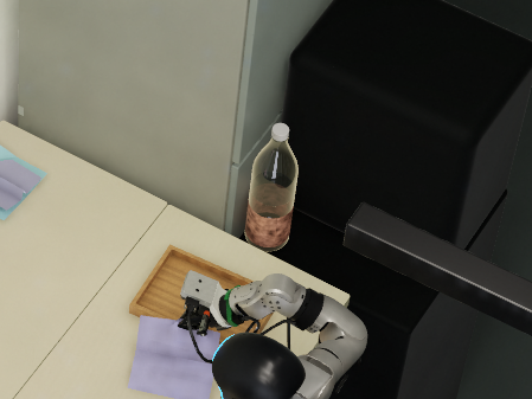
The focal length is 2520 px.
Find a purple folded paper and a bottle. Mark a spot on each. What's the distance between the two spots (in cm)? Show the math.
Purple folded paper: at (1, 186), depth ≈ 475.3 cm
Bottle: at (277, 159), depth ≈ 454.7 cm
Difference in the image plane ≈ 50.7 cm
Depth difference = 475.3 - 454.7 = 20.6 cm
Straight-line distance = sqrt(difference in the image plane^2 + depth difference^2) = sqrt(50.7^2 + 20.6^2) = 54.7 cm
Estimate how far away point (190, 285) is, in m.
4.316
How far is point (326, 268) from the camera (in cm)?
471.8
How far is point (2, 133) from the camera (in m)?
4.847
